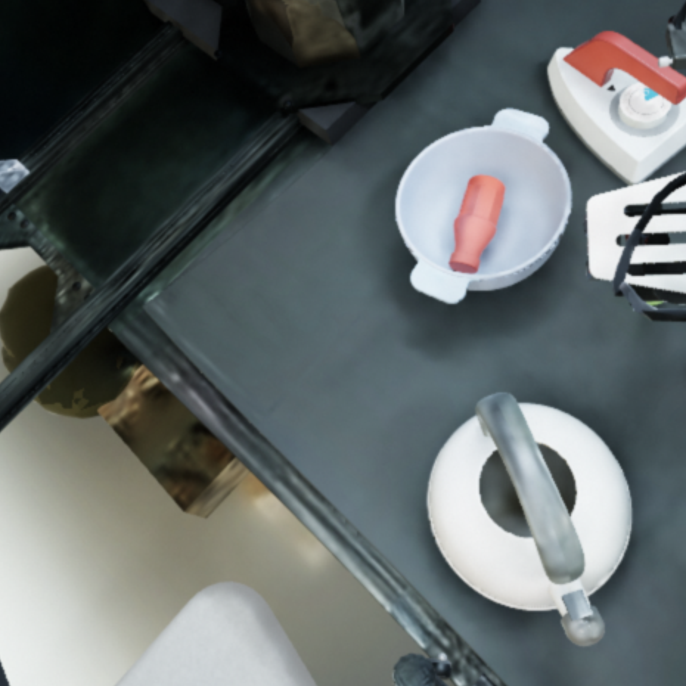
- What's the camera depth reading for the spot at (x=549, y=216) (mm)?
- Maybe 509 millimeters.
- Give me the range from the camera to the spot at (x=160, y=301). Give it in mm.
- I'd say 579 millimeters.
- How far from the camera would you say the spot at (x=86, y=145) is (mm)?
- 657 millimeters from the camera.
- Estimate the distance from the camera to the white kettle at (x=518, y=514). Give it in mm.
- I'd say 464 millimeters.
- Camera distance of the spot at (x=379, y=486) (mm)?
- I'd estimate 492 millimeters.
- Camera-to-spot at (x=574, y=19) range (mm)?
- 586 millimeters or so.
